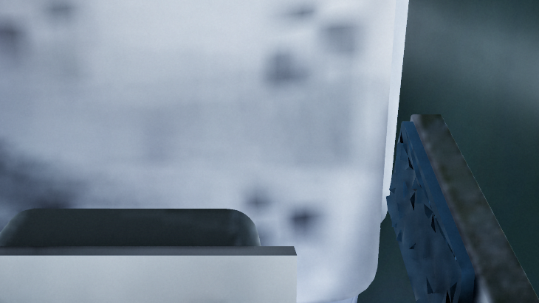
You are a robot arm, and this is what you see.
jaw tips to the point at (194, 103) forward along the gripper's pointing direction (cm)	1
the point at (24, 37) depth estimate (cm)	15
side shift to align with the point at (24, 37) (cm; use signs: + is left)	3
